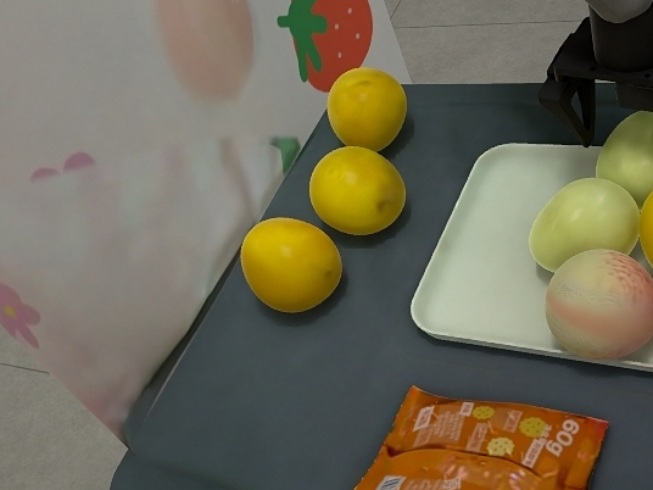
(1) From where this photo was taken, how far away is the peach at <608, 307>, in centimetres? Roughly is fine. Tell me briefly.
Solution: Approximately 59 centimetres.
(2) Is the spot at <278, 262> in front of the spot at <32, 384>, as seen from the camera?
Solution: yes
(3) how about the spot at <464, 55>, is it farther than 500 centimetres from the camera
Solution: no
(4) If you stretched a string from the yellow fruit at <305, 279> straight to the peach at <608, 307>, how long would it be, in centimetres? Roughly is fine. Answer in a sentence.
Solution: That's roughly 25 centimetres.
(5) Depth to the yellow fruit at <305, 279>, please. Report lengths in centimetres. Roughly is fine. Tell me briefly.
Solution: Close to 72 centimetres.
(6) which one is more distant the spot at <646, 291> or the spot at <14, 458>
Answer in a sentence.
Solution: The spot at <14, 458> is the farther one.
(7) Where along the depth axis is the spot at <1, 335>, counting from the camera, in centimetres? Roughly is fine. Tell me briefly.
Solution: Estimated at 206 centimetres.
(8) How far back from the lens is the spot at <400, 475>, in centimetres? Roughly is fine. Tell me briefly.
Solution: About 60 centimetres from the camera.
